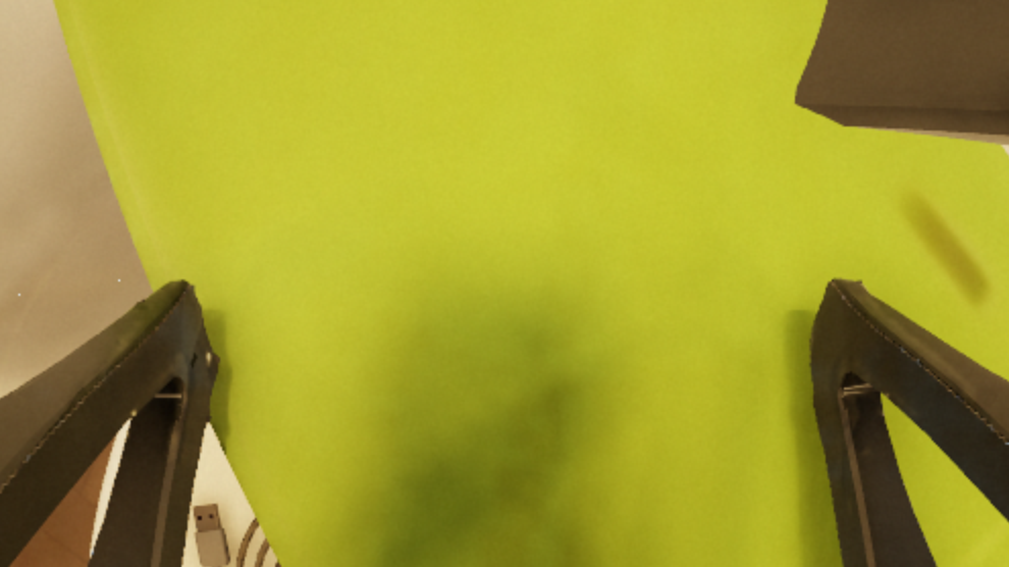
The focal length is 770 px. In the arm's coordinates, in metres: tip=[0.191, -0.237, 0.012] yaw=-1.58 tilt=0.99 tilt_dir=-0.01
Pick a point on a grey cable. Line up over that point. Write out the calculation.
Grey cable: at (210, 529)
Spot straight below the gripper: (512, 332)
Error right in the picture ≈ -0.134 m
Error up in the picture ≈ -0.051 m
Picture right, in the arm's axes = (cos(yaw), sin(yaw)) = (cos(-1.58), sin(-1.58)) = (-0.009, -1.000)
Picture up, in the arm's axes = (-sin(yaw), cos(yaw)) = (1.000, -0.009)
Move = error right · picture right + error up · picture up = -0.134 · (-0.009, -1.000) + (-0.051) · (1.000, -0.009) = (-0.050, 0.134) m
New position = tip + move = (0.191, -0.237) + (-0.050, 0.134) = (0.141, -0.103) m
Length of the move = √((-0.050)² + 0.134²) = 0.143 m
Lined up to begin with (within 0.02 m)? 0.143 ≥ 0.02, so no
